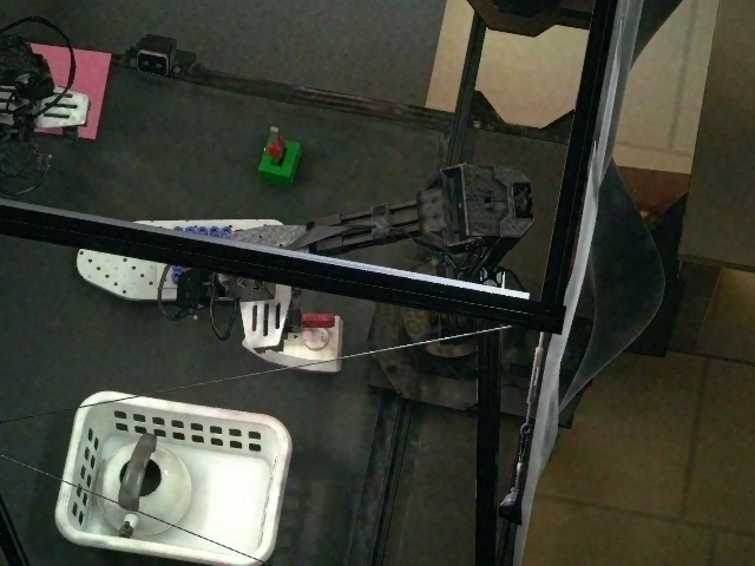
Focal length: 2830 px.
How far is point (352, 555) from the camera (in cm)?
363.8
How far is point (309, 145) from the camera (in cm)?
384.7
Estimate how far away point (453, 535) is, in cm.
364.9
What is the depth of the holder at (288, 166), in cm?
397.7
